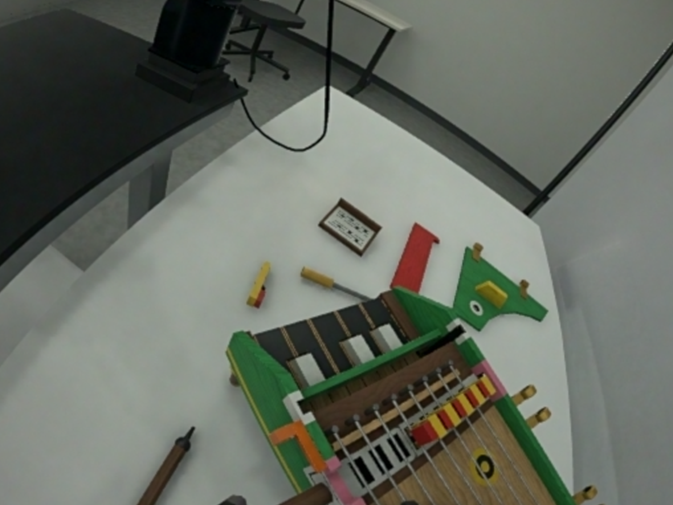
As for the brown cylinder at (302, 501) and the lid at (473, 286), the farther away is the lid.
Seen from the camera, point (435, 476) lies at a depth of 21.3 cm.
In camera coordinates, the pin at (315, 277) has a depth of 41.6 cm.
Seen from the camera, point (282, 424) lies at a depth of 21.4 cm.
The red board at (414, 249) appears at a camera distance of 54.2 cm.
